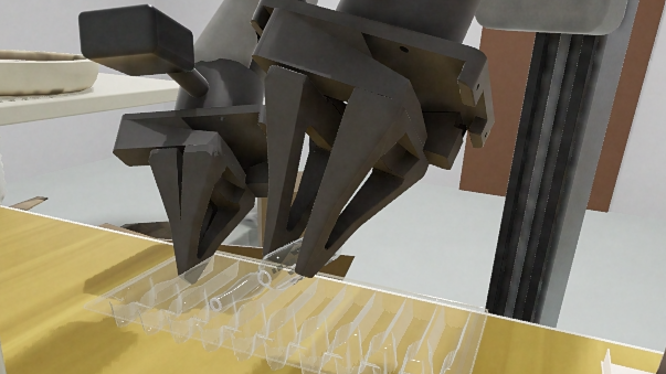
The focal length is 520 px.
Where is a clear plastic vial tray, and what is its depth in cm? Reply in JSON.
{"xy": [421, 348], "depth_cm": 24.7}
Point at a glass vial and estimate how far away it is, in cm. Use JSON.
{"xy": [283, 274], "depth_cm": 21.4}
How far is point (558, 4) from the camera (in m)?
0.592
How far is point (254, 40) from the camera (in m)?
0.350
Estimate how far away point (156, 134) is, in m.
0.319
